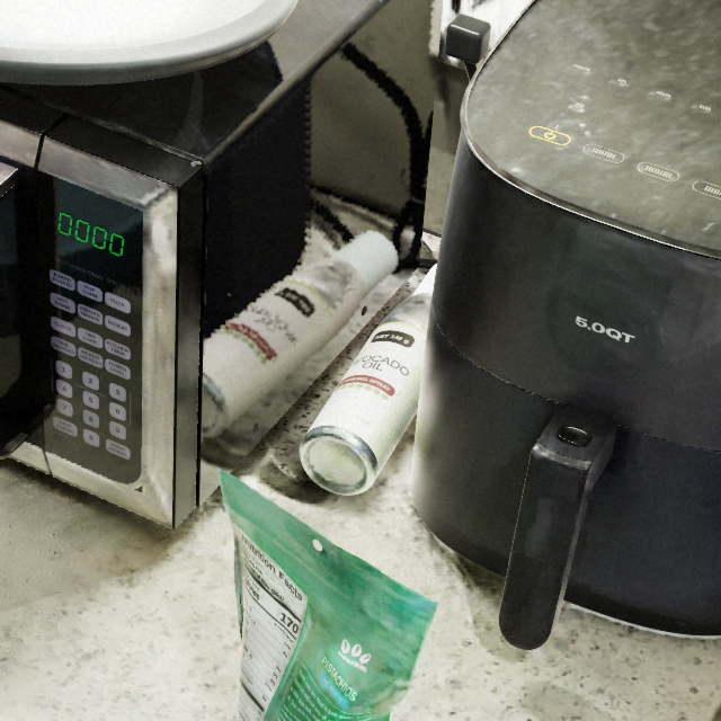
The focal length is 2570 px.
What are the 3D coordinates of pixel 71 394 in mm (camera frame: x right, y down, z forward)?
(-171, 20, 1520)

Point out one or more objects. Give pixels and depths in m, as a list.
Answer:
- green bag (296,635): 1.360 m

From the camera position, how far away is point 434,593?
5.109 feet

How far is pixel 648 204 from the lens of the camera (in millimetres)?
1387

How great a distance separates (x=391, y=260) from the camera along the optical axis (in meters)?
1.72

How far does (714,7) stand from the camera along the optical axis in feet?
5.00

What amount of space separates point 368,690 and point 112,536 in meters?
0.31

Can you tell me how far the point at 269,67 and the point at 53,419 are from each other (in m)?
0.25

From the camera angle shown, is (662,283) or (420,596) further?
(662,283)

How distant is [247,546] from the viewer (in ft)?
4.51

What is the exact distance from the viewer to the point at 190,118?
4.718 ft

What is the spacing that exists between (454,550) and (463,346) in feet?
0.51

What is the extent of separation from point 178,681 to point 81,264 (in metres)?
0.25

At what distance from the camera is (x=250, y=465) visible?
1636 millimetres

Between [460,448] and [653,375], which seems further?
[460,448]

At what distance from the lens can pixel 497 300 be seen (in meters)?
1.45

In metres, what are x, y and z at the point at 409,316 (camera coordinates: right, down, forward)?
(0.032, -0.029, 1.680)

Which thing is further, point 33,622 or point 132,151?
point 33,622
